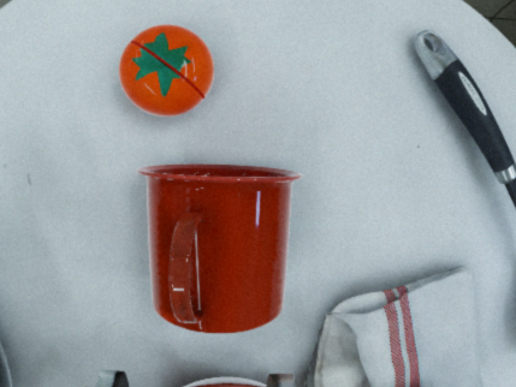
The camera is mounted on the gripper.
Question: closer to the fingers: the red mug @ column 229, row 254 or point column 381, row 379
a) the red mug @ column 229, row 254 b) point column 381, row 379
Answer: a) the red mug @ column 229, row 254

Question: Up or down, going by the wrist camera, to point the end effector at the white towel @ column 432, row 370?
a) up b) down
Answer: b) down

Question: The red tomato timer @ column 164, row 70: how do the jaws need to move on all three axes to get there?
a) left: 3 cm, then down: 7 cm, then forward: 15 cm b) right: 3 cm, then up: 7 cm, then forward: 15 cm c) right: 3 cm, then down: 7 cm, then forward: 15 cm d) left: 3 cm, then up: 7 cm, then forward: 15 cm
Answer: d) left: 3 cm, then up: 7 cm, then forward: 15 cm

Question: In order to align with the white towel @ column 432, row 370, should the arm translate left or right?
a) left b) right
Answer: b) right

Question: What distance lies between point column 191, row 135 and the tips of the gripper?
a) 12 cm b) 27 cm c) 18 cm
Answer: c) 18 cm

